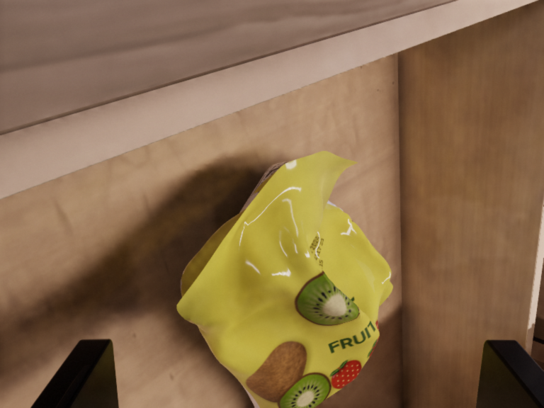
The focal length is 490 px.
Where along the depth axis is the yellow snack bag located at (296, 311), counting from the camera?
Somewhere near 19.9 centimetres.

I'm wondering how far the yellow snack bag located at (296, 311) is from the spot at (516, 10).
Roughly 18.0 centimetres.

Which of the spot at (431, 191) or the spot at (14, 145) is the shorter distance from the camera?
The spot at (14, 145), I think.

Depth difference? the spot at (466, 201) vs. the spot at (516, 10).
Roughly 6.1 centimetres farther from the camera.

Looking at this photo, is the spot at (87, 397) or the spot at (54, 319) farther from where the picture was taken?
The spot at (54, 319) is further.

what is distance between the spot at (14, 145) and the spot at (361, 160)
Best guess: 24.0 centimetres.

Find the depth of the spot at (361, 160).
Depth: 29.3 centimetres.

